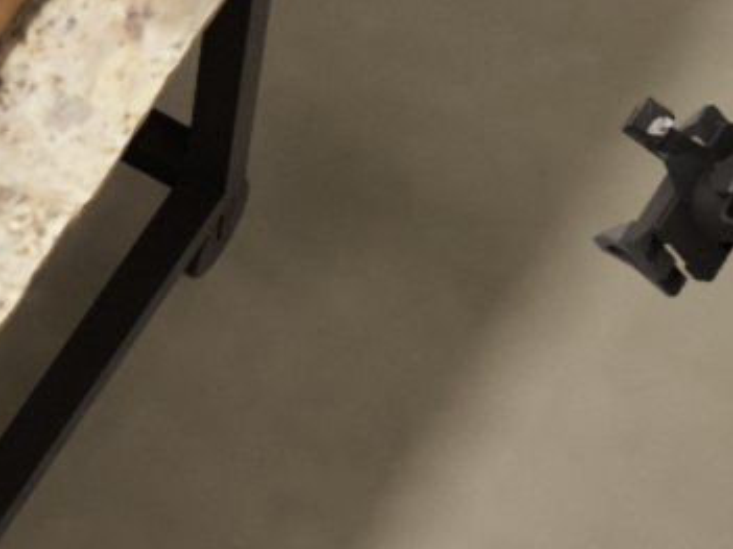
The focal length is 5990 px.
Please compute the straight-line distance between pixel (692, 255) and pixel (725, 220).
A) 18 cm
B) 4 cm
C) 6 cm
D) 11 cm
C)
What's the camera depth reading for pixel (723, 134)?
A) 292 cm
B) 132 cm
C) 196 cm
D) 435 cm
D)
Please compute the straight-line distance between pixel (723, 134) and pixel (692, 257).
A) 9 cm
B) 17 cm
A)
